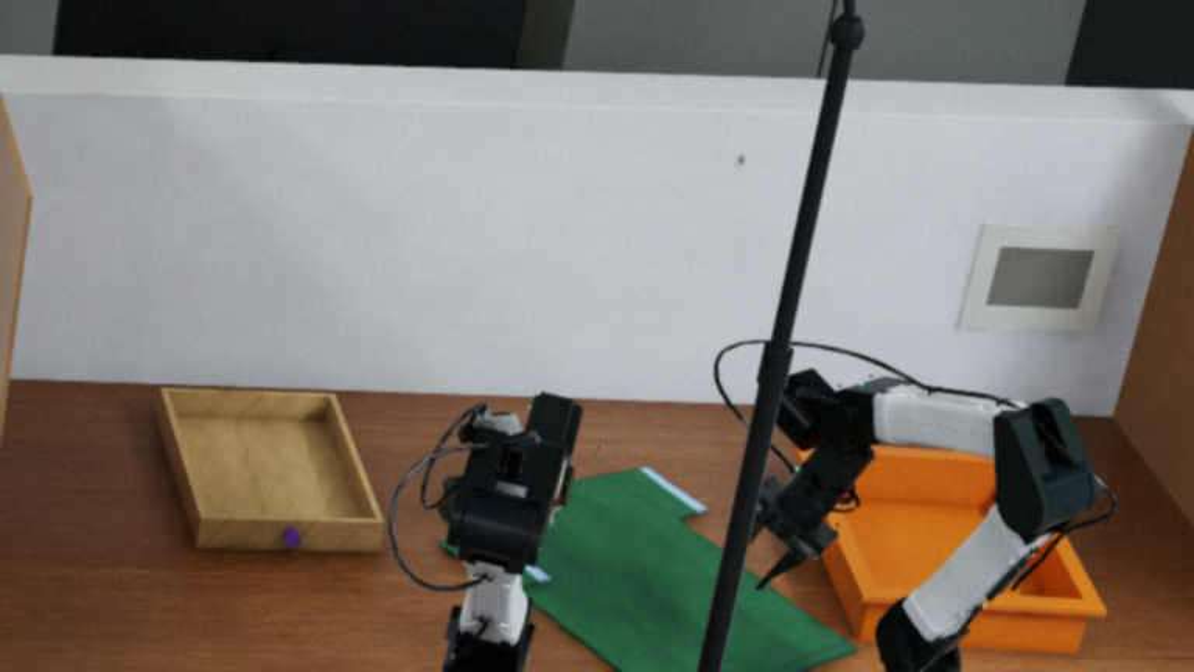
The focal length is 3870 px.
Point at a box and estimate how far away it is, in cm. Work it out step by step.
Position in the image: (247, 490)
Opposite edges: (171, 467), (365, 472)
Size in the image = √((365 − 171)² + (472 − 467)²) = 194 px
True size ≈ 22.3 cm
Depth = focal length × true size ÷ size in the image = 3870 × 22.3 ÷ 194 = 444.9 cm
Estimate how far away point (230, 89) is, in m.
4.51
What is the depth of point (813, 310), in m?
4.84
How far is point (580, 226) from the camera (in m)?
4.69
